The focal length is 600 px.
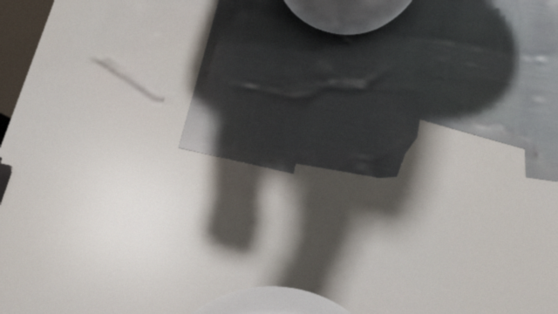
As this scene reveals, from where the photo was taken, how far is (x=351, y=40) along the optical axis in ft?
0.85

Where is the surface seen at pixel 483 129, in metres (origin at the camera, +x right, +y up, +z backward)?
(0.084, 0.011, -0.246)

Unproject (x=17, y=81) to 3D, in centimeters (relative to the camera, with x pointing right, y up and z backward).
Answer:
(-48.0, 13.9, -109.5)

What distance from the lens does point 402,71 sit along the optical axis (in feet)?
0.83

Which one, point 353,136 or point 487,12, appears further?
point 487,12

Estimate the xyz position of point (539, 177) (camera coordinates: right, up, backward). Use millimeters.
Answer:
(105, -8, -239)

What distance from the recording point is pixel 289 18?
26.2 cm

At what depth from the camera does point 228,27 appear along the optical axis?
0.26m

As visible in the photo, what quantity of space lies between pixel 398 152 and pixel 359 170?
1.8 cm

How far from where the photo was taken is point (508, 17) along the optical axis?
0.27 metres

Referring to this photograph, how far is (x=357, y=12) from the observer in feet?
0.77

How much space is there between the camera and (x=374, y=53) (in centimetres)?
25.7

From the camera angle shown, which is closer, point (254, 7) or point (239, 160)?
point (239, 160)

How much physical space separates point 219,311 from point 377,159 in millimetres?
171

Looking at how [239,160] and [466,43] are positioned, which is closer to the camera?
[239,160]

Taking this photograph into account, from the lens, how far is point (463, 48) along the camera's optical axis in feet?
0.85

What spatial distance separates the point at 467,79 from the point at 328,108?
2.43 inches

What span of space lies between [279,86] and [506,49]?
3.98 inches

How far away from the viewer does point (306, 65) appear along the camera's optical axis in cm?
25.4

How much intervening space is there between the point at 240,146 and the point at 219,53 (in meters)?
0.04

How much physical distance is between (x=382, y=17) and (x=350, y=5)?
1.8 centimetres
